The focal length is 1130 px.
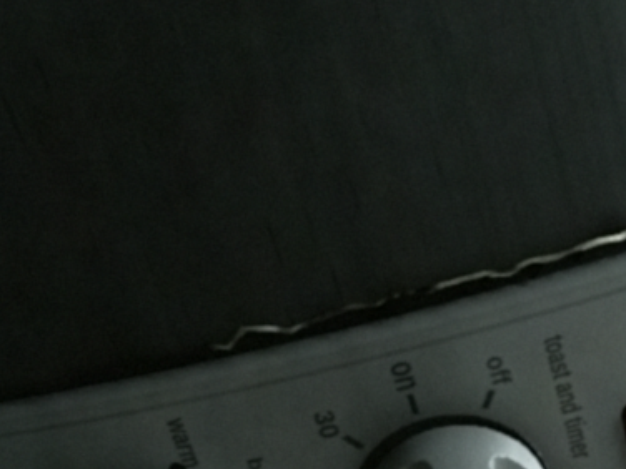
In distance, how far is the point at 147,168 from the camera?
19.3 centimetres

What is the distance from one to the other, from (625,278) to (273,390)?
66 mm

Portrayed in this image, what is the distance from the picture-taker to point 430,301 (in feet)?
0.653

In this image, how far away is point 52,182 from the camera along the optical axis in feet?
0.642

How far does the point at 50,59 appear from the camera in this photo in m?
0.187

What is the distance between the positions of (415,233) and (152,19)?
0.057 m

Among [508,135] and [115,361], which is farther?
[115,361]

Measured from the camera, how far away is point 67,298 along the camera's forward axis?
20.5 centimetres

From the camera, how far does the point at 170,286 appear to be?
20.1 centimetres

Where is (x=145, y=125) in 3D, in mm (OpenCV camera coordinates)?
(-28, -18, 190)

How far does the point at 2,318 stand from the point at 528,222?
0.097 metres

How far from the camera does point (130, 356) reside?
208 mm

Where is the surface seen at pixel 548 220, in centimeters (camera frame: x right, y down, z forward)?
(4.1, -0.2, 19.4)

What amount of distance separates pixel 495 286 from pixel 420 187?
23 mm

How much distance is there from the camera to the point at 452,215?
194mm

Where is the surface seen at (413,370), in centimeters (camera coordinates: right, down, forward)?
(1.8, 2.4, 20.2)

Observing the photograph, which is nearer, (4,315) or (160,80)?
(160,80)

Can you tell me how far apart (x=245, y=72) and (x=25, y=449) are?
3.41 inches

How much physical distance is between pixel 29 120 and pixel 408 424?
0.283 feet

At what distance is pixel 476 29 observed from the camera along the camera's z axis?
182 mm
